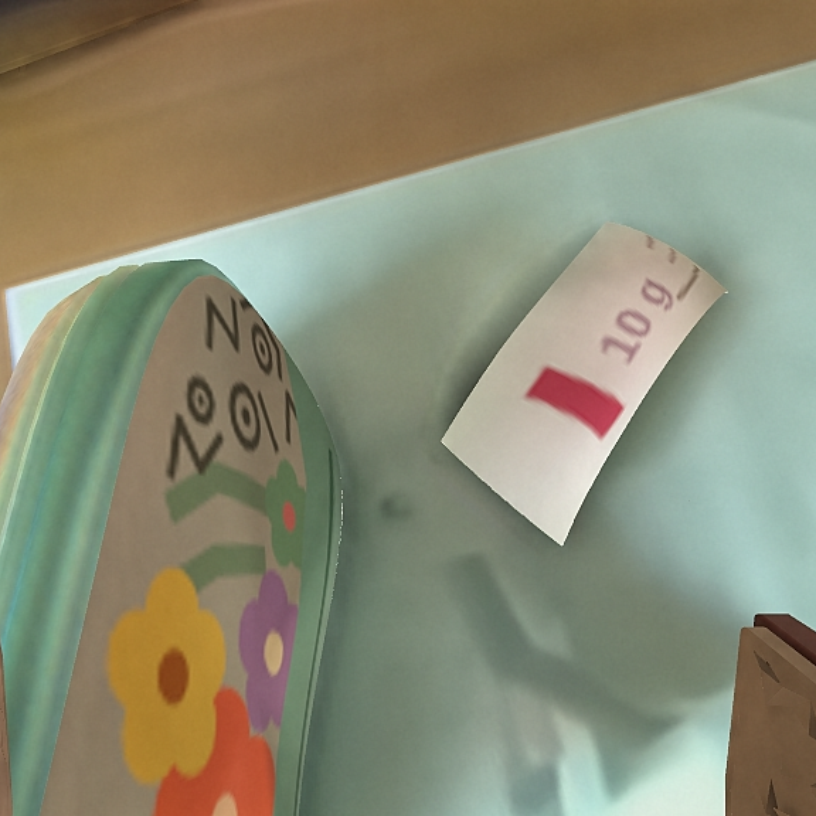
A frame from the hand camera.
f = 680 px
From the wrist camera, does the white sachet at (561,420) show up left or right of the gripper? Right
How far forward along the tool axis does the white sachet sit relative to the gripper's fingertips? Roughly 15.6 cm
How much lateral travel brings the tool tip in line with pixel (546,228)? Right 7.6 cm
sideways offset pixel (777,475) vs gripper Right 14.8 cm
What advance is still needed to bring the fingertips level with pixel (546,228)? Roughly 21.9 cm
How far is pixel (777,475) beyond where the jaws currently end, along the gripper axis? Roughly 16.9 cm
